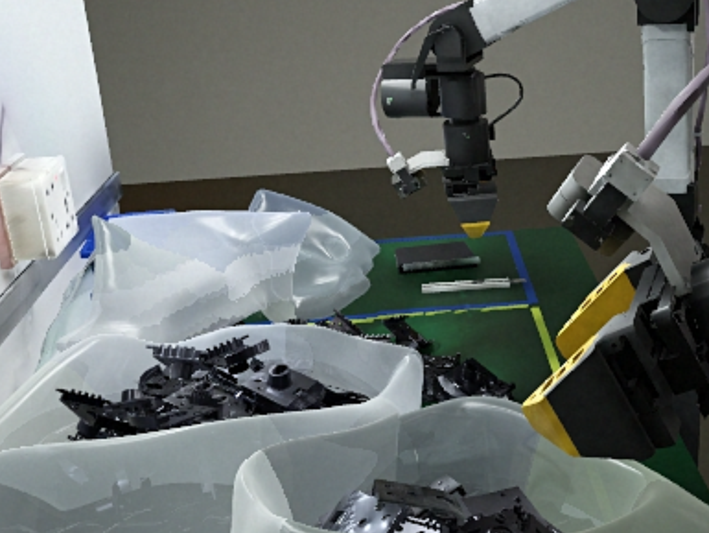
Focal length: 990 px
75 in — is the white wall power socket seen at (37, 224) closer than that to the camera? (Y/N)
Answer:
Y
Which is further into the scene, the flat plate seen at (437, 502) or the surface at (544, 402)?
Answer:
The flat plate seen at (437, 502)
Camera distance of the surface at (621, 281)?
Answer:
21 in
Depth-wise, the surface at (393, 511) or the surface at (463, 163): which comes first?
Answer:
The surface at (393, 511)
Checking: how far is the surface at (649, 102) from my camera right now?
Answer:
44 in
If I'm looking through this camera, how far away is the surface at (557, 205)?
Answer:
19 in
